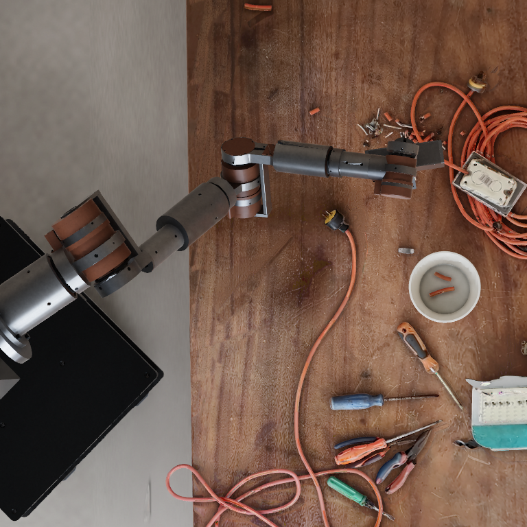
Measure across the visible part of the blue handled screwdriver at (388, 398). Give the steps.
Real span: about 21.4 cm
Edges: (329, 402), (438, 396)
Span in pixels = sqrt((438 - 329)^2 + (402 - 396)^2) = 109 px
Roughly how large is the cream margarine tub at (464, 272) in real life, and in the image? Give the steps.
Real span: about 13.6 cm
Edges: (408, 286), (481, 286)
Span in pixels = 481 - 408 = 73 px
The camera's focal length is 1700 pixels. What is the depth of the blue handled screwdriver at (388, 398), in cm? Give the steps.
Depth = focal length * real span / span in pixels = 1700 * 21.4 / 109 = 333.8 cm
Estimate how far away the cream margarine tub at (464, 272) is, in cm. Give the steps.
Depth = focal length * real span / span in pixels = 1700 * 13.6 / 73 = 316.7 cm
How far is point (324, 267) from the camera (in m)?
3.369
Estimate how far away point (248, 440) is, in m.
3.367
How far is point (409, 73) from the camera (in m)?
3.371
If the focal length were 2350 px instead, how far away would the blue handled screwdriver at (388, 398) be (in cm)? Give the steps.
Depth = focal length * real span / span in pixels = 2350 * 21.4 / 109 = 461.4 cm
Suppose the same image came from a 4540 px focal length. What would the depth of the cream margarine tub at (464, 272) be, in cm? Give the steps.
Depth = focal length * real span / span in pixels = 4540 * 13.6 / 73 = 845.8 cm
